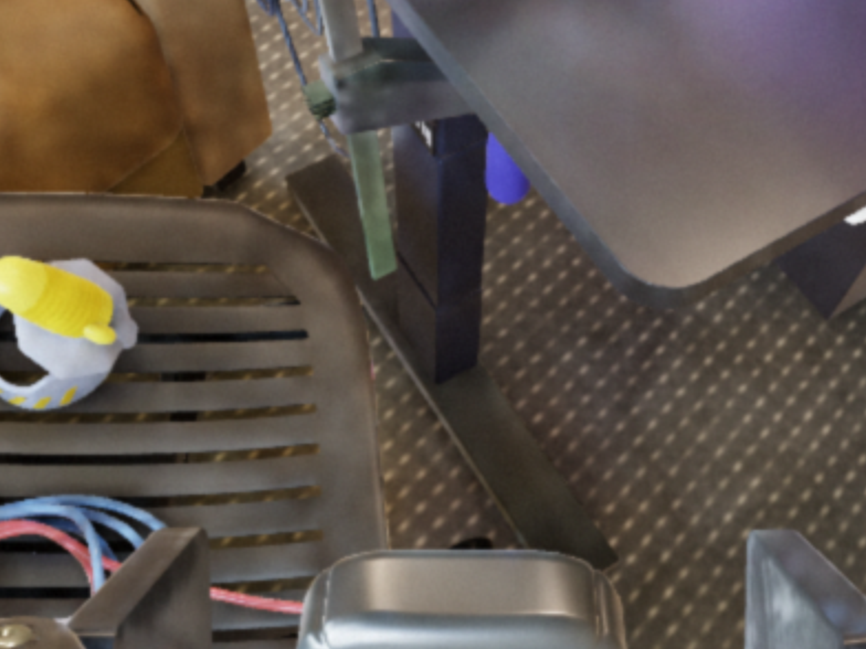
Measured from the fingertips, pixel x=314, y=625 is 0.028 metres away.
